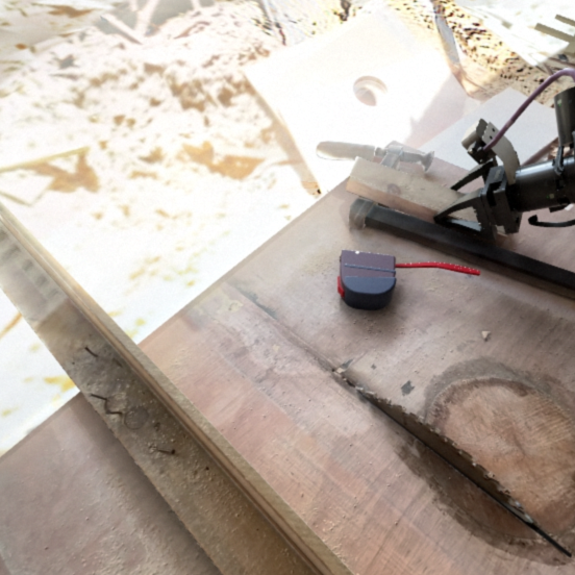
Q: What's the depth of pixel x=426, y=76 in this frame?
A: The depth is 188.9 centimeters.
Q: Depth estimate for the long wooden strip at x=251, y=510, please.
A: The camera is 38.5 centimeters from the long wooden strip at x=251, y=510.
Q: Farther one, pixel x=427, y=235 or the saw blade at x=443, y=448?
A: I think pixel x=427, y=235.
Q: Find the real distance, not the image one, between pixel x=401, y=126 and the long wooden strip at x=251, y=510.
A: Around 170.0 centimeters.
Q: Pixel x=128, y=366 — depth?
A: Around 48.5 centimeters.
Q: Is pixel x=513, y=90 more than 73 centimeters from where the picture was taken? (Y/N)
A: Y.
Q: Depth reading at pixel x=490, y=190?
A: Around 53.7 centimeters.
